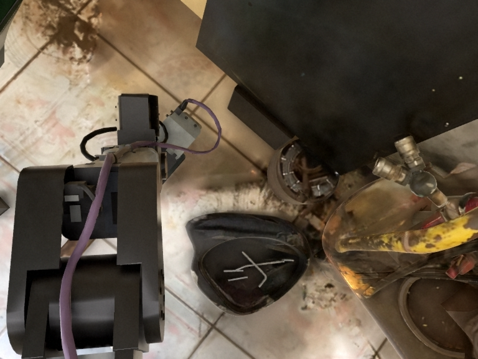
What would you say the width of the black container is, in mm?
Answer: 232 millimeters
